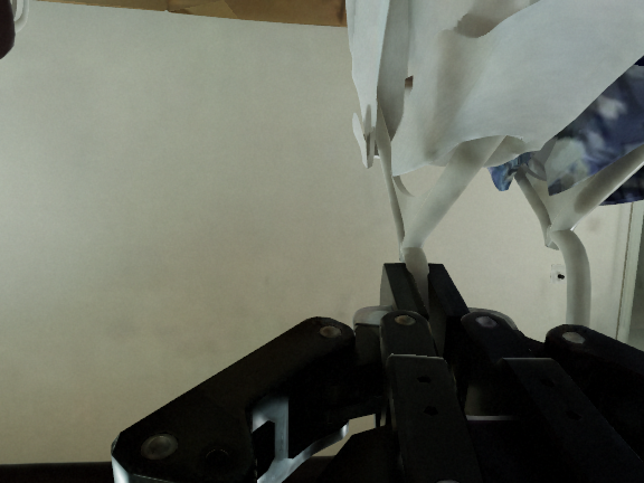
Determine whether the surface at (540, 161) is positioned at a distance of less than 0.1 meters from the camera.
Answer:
no
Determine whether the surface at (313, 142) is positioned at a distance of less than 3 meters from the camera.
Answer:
yes
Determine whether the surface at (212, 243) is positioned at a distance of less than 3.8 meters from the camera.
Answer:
yes
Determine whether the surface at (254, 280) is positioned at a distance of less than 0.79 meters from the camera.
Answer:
no
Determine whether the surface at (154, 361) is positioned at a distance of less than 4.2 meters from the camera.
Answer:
yes
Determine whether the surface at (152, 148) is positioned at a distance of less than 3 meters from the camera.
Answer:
yes
